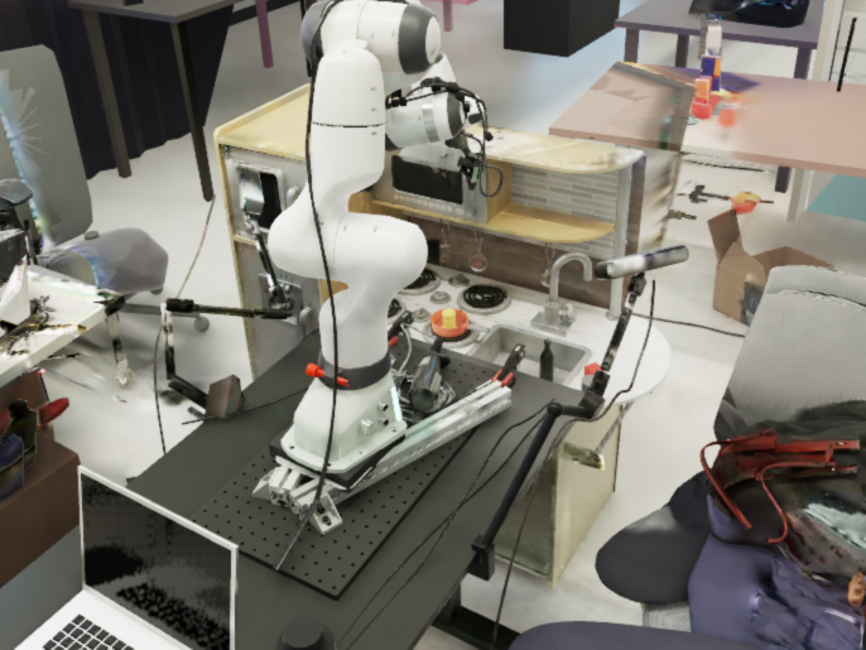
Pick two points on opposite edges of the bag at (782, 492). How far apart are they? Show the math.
Actual span ≈ 23.2 cm
Edge pixels: (782, 421), (782, 556)
Span in pixels = 556 − 421 = 135 px
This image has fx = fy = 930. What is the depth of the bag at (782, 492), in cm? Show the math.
Depth = focal length × actual span ÷ span in pixels = 930 × 23.2 ÷ 135 = 159.8 cm
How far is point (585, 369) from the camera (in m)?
2.020
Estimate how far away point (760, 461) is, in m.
1.584
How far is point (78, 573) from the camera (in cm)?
145.2
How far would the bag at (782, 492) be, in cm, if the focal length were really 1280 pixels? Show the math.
Depth = focal length × actual span ÷ span in pixels = 1280 × 23.2 ÷ 135 = 220.0 cm
